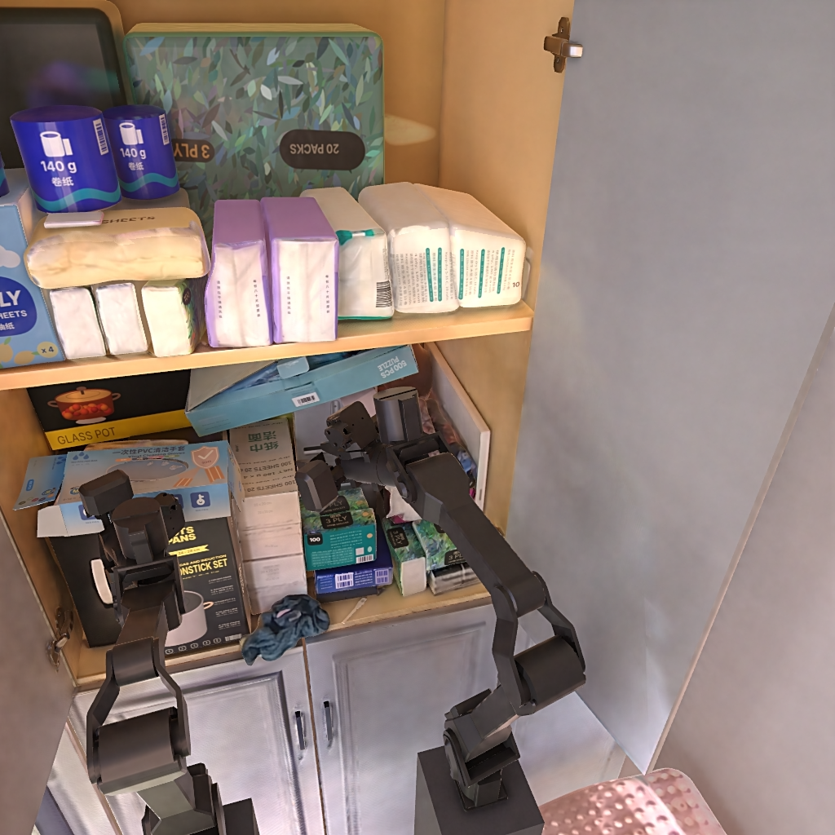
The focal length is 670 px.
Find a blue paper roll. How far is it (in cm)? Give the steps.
Location: (59, 174)
Endpoints: (25, 169), (110, 148)
Apparent size = sqrt((110 - 25)**2 + (169 - 148)**2) = 88 px
Physical size ~ 10.6 cm
Distance from the camera = focal length * physical size / apparent size = 670 * 10.6 / 88 = 80.7 cm
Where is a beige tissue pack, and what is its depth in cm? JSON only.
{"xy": [164, 240], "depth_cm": 83.1}
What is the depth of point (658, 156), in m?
0.743
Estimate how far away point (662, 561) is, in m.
0.909
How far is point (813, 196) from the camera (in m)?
0.606
